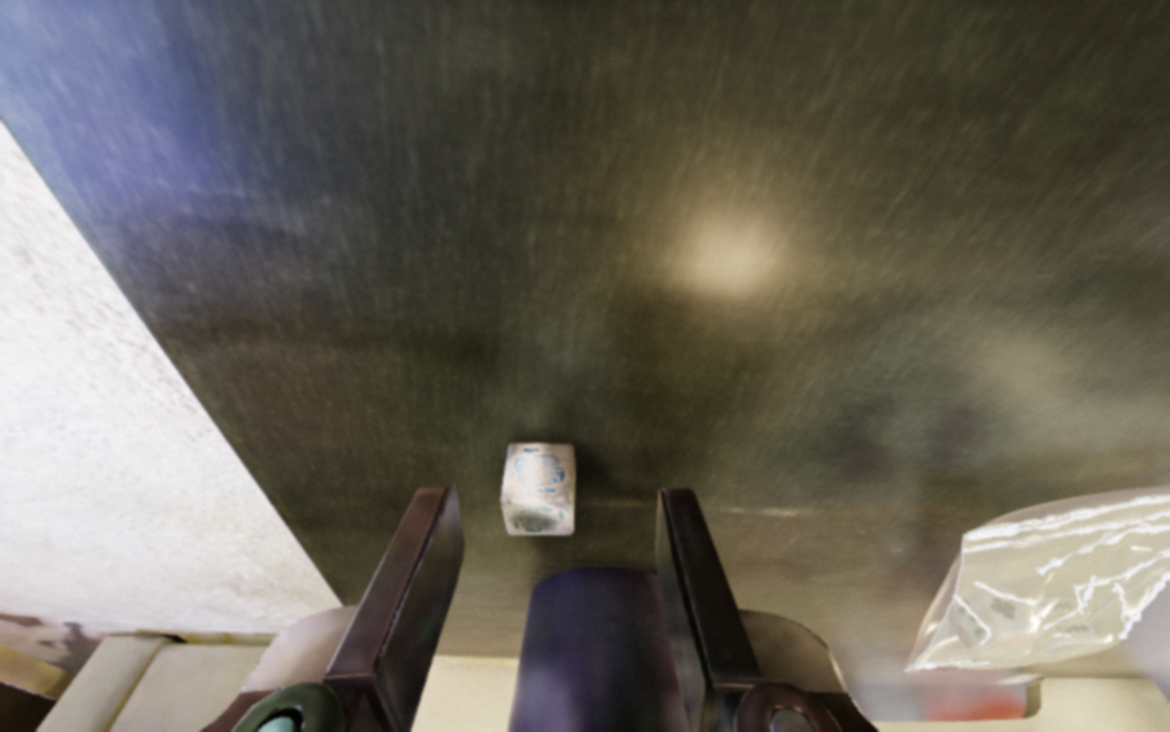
<question>Hey, how wide's the white box at [550, 502]?</question>
<answer>16 millimeters or so.</answer>
<question>How far is the white box at [550, 502] from me, looking through this camera?</question>
<answer>Looks like 95 millimeters.</answer>
